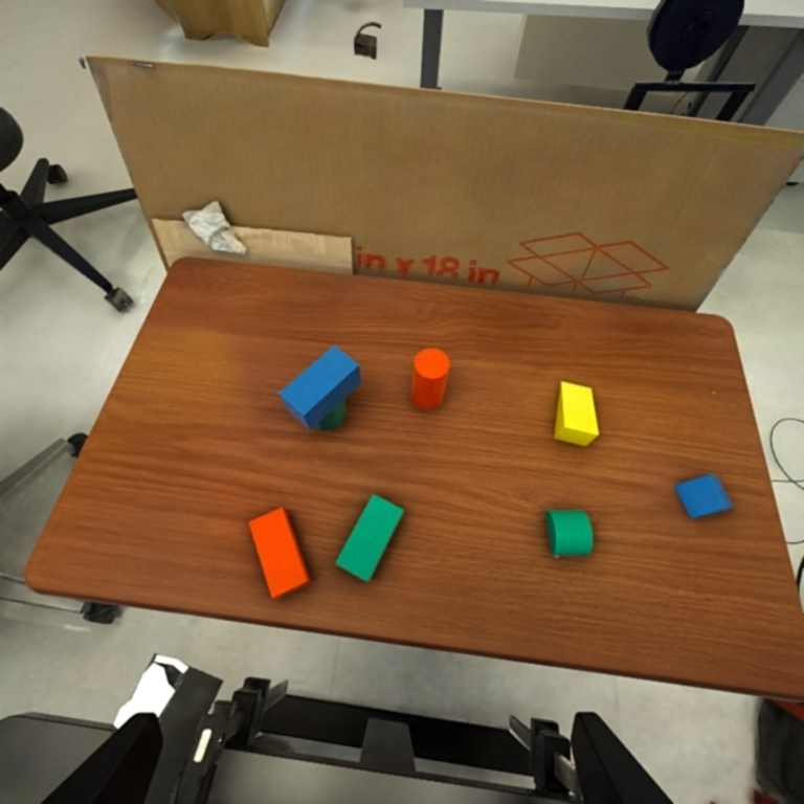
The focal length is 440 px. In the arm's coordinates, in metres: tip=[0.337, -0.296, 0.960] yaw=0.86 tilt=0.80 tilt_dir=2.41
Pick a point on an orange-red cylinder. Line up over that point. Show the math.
Orange-red cylinder: pixel (430, 360)
Spot straight below the gripper: (389, 631)
Gap right in the image ≈ 0.035 m
Gap up in the image ≈ 0.211 m
Image right, in the arm's axes = (cos(yaw), sin(yaw)) = (cos(0.86), sin(0.86)) = (0.652, 0.758)
Image up, in the arm's axes = (-sin(yaw), cos(yaw)) = (-0.758, 0.652)
Move = gap right × image right + gap up × image up = 0.035 × (0.652, 0.758) + 0.211 × (-0.758, 0.652) = (-0.137, 0.164) m
Goal = tip + move = (0.337, -0.296) + (-0.137, 0.164) = (0.200, -0.132) m
Distance to move = √((-0.137)² + 0.164²) = 0.214 m
Lined up already (within 0.02 m)? 0.214 ≥ 0.02, so no
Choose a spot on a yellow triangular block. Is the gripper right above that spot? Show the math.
Yellow triangular block: pixel (582, 419)
Spot straight below the gripper: (389, 631)
Gap right in the image ≈ 0.168 m
Gap up in the image ≈ 0.177 m
Image right, in the arm's axes = (cos(yaw), sin(yaw)) = (cos(0.86), sin(0.86)) = (0.652, 0.758)
Image up, in the arm's axes = (-sin(yaw), cos(yaw)) = (-0.758, 0.652)
Move = gap right × image right + gap up × image up = 0.168 × (0.652, 0.758) + 0.177 × (-0.758, 0.652) = (-0.025, 0.243) m
Goal = tip + move = (0.337, -0.296) + (-0.025, 0.243) = (0.312, -0.053) m
Distance to move = √((-0.025)² + 0.243²) = 0.244 m
Lined up (within 0.02 m)? 0.244 ≥ 0.02, so no
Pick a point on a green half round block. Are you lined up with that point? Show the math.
Green half round block: pixel (577, 531)
Spot straight below the gripper: (389, 631)
Gap right in the image ≈ 0.149 m
Gap up in the image ≈ 0.083 m
Image right, in the arm's axes = (cos(yaw), sin(yaw)) = (cos(0.86), sin(0.86)) = (0.652, 0.758)
Image up, in the arm's axes = (-sin(yaw), cos(yaw)) = (-0.758, 0.652)
Move = gap right × image right + gap up × image up = 0.149 × (0.652, 0.758) + 0.083 × (-0.758, 0.652) = (0.034, 0.167) m
Goal = tip + move = (0.337, -0.296) + (0.034, 0.167) = (0.371, -0.129) m
Distance to move = √(0.034² + 0.167²) = 0.170 m
Lined up (within 0.02 m)? 0.170 ≥ 0.02, so no
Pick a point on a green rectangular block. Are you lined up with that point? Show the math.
Green rectangular block: pixel (371, 541)
Spot straight below the gripper: (389, 631)
Gap right in the image ≈ -0.011 m
Gap up in the image ≈ 0.075 m
Image right, in the arm's axes = (cos(yaw), sin(yaw)) = (cos(0.86), sin(0.86)) = (0.652, 0.758)
Image up, in the arm's axes = (-sin(yaw), cos(yaw)) = (-0.758, 0.652)
Move = gap right × image right + gap up × image up = -0.011 × (0.652, 0.758) + 0.075 × (-0.758, 0.652) = (-0.064, 0.041) m
Goal = tip + move = (0.337, -0.296) + (-0.064, 0.041) = (0.273, -0.255) m
Distance to move = √((-0.064)² + 0.041²) = 0.076 m
Lined up (within 0.02 m)? 0.076 ≥ 0.02, so no
